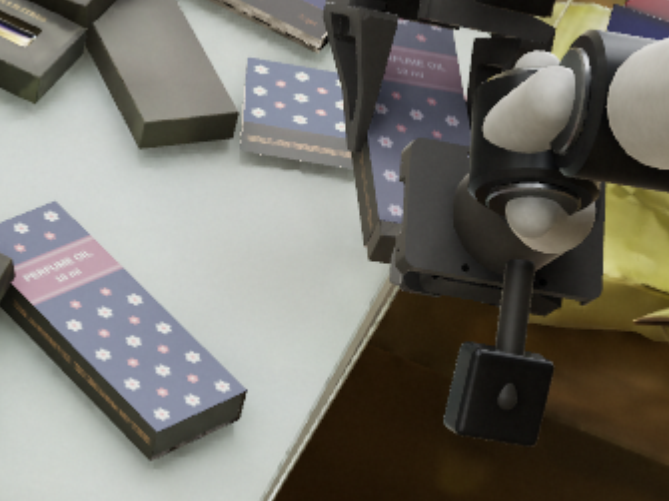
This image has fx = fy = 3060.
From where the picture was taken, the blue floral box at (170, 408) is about 1.54 metres away.
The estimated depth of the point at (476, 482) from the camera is 2.06 metres.
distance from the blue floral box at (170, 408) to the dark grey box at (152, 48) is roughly 0.29 metres
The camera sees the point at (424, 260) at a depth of 1.43 metres.
